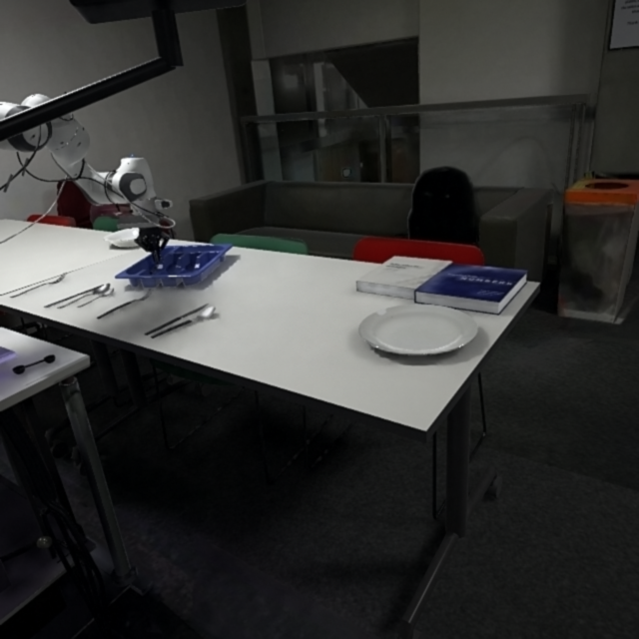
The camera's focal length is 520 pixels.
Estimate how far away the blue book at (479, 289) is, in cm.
131.4
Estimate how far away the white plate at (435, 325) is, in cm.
111.8
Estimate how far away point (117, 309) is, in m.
1.476
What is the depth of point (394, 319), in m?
1.242
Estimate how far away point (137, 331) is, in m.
1.331
